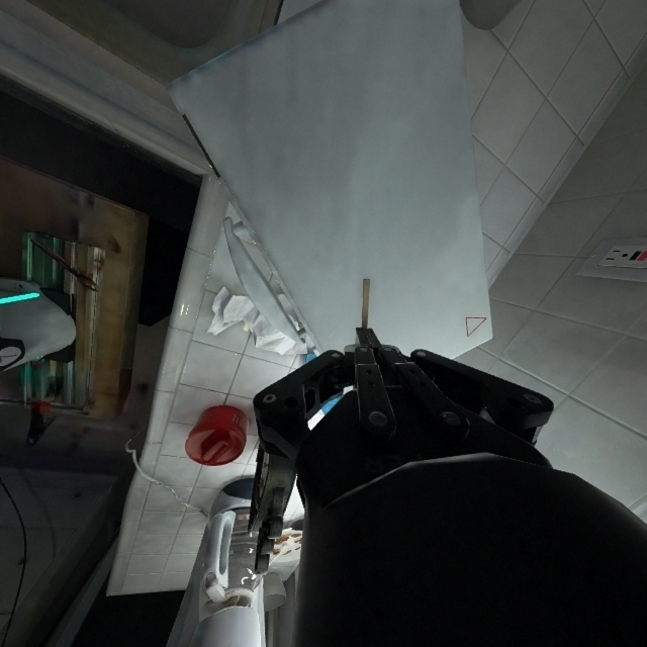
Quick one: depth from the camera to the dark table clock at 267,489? 0.329 m.
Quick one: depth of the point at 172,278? 0.892 m.
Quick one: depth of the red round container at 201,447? 0.430 m.
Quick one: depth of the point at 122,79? 0.259 m.
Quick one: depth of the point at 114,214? 0.419 m.
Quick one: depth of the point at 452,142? 0.178 m.
